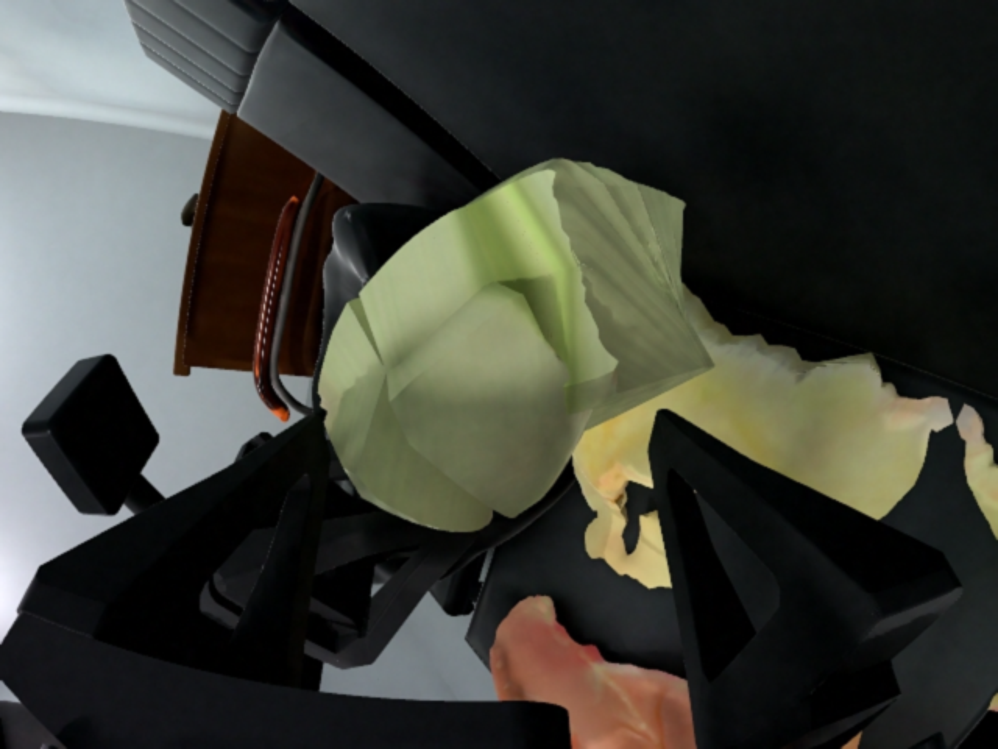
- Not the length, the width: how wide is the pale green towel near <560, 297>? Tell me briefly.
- Maybe 2.5 in.
